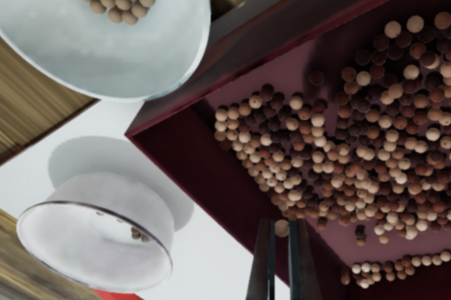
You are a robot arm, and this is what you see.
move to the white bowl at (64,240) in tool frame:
Left by 18.0 centimeters, down by 8.2 centimeters and forward by 11.1 centimeters
